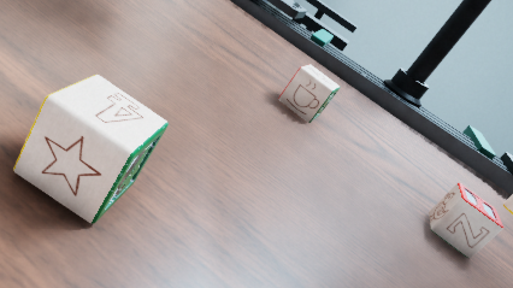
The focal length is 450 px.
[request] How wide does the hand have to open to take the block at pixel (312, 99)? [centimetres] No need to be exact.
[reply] around 3 centimetres
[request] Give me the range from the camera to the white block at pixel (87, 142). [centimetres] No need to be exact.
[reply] around 13 centimetres
